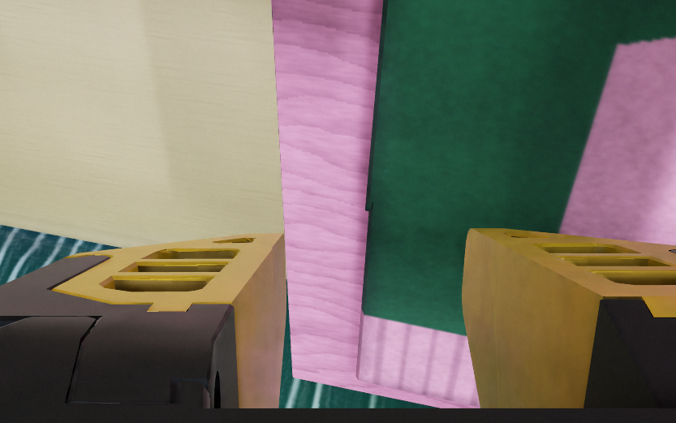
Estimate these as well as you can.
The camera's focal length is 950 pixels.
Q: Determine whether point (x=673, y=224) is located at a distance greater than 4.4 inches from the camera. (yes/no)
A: Yes.
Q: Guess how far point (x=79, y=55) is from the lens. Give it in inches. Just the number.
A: 12.1
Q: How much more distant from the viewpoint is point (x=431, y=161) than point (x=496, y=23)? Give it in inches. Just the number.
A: 1.1
